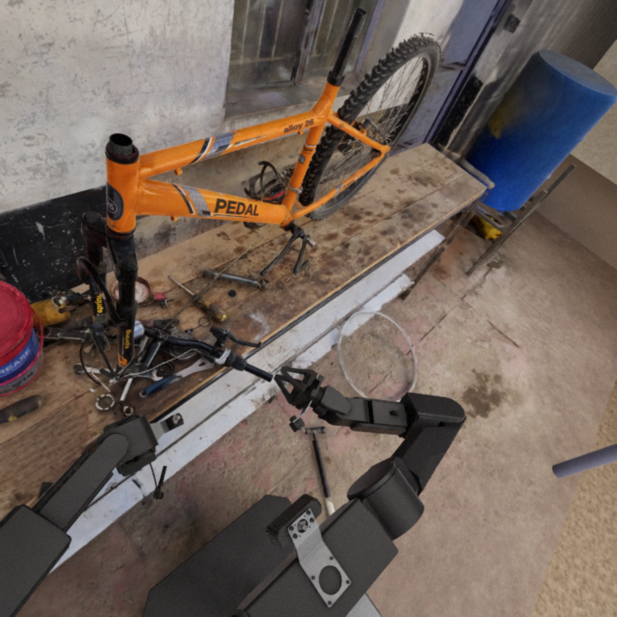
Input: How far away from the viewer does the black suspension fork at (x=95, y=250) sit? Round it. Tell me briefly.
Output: Roughly 0.7 m.
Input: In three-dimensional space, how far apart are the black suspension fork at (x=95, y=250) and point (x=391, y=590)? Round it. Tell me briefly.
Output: 1.8 m or so.
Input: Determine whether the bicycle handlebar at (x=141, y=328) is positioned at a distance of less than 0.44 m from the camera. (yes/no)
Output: no
